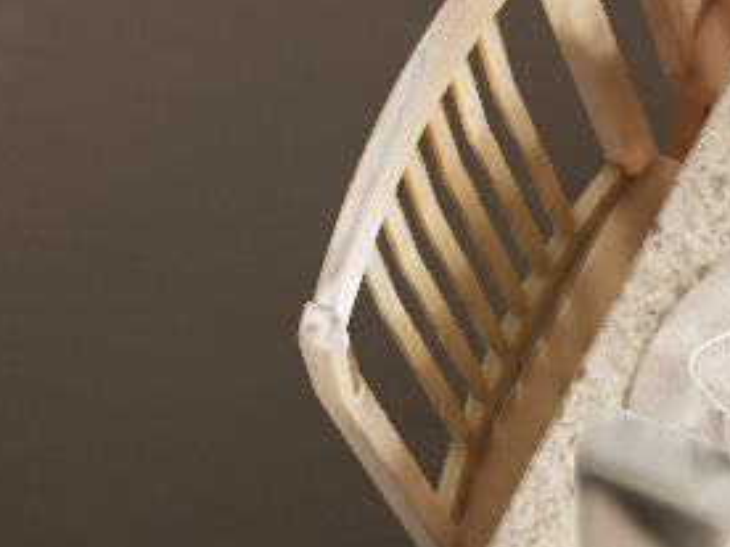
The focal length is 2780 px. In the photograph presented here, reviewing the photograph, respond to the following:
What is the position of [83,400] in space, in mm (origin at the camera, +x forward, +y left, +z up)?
(3297, 335, -151)

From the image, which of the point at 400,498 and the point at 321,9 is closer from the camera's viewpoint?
the point at 400,498

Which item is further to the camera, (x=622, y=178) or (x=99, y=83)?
(x=99, y=83)

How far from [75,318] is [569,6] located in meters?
1.099

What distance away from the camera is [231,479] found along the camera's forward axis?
10.625 feet

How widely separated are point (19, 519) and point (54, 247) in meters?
0.353

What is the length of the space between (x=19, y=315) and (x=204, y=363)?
0.784 feet

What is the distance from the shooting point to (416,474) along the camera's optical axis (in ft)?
7.912

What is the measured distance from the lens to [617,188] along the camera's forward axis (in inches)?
104.67

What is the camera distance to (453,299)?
3309 mm

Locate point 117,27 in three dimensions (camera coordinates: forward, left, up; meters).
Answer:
(3.507, 0.313, 0.311)

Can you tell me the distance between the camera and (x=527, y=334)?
2609 mm

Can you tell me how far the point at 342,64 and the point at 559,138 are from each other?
0.290 meters

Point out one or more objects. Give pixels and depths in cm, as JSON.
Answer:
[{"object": "bar chair", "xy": [472, 511], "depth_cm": 253.8}]

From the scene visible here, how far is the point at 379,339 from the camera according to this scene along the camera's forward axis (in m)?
3.296

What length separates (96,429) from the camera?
129.13 inches

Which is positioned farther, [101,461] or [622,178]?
[101,461]

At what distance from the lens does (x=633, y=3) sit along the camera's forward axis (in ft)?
11.337
